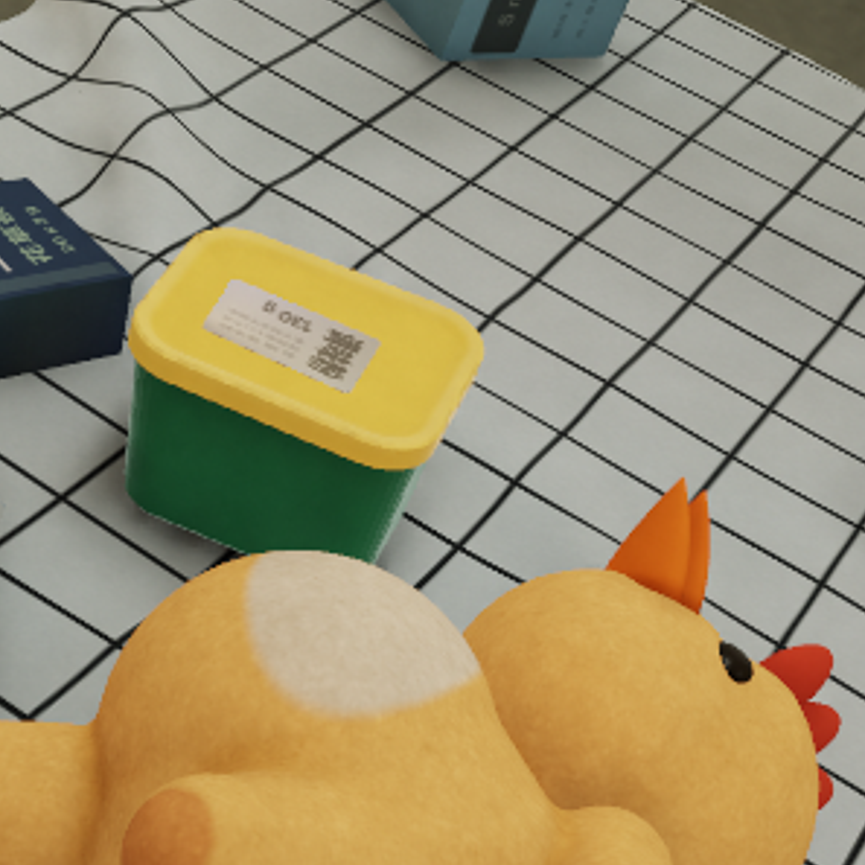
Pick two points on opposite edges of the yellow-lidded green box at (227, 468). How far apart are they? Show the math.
Real size ≈ 7.9 cm
Endpoints: (128, 434), (395, 528)
Size in pixels = sqrt((395 - 128)^2 + (528 - 434)^2) = 283 px
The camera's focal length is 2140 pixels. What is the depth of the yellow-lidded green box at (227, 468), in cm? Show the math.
Depth = focal length * real size / size in pixels = 2140 * 7.9 / 283 = 59.7 cm
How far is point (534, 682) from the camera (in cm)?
47.7
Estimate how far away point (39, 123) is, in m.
0.77
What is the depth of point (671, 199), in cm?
83.3
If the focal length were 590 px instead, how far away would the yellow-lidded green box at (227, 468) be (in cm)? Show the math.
Depth = focal length * real size / size in pixels = 590 * 7.9 / 283 = 16.5 cm
